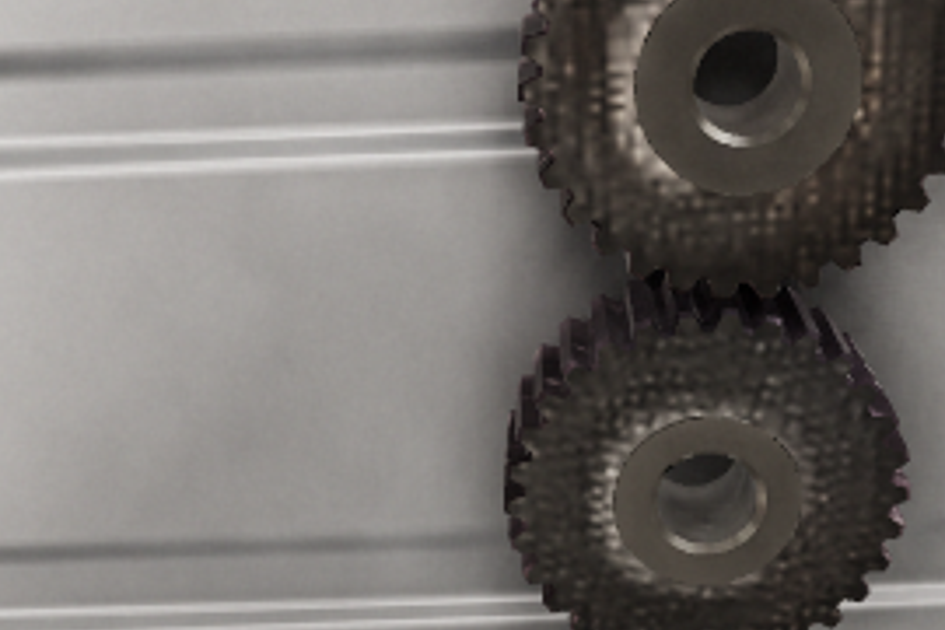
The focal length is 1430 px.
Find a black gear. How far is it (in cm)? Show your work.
Position in the image: (757, 565)
Opposite edges: (504, 466), (909, 487)
Size in pixels = √((909 − 504)² + (487 − 466)²) = 406 px
Real size ≈ 3.2 cm
Distance = focal length × real size / size in pixels = 1430 × 3.2 / 406 = 11.3 cm
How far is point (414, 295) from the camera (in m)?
0.118
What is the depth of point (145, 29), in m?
0.110
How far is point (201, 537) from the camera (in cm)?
12.6
